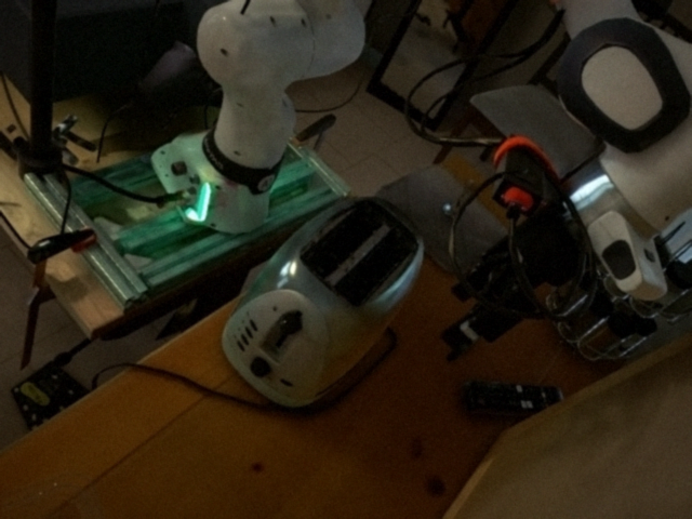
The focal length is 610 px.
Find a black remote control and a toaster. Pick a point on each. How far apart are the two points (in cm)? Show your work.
Black remote control: pixel (521, 403), depth ≈ 89.3 cm
Toaster: pixel (307, 291), depth ≈ 66.1 cm
Gap across the image ≈ 34.8 cm
Depth gap = 89.3 − 66.1 = 23.2 cm
Total distance = √(gap across the image² + depth gap²) = √(34.8² + 23.2²) = 41.8 cm
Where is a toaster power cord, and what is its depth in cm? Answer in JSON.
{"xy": [307, 411], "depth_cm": 77.0}
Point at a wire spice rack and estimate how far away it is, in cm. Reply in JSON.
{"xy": [556, 324], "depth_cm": 105.2}
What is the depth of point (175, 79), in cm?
98.1
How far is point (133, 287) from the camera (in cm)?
90.6
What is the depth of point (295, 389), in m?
0.723
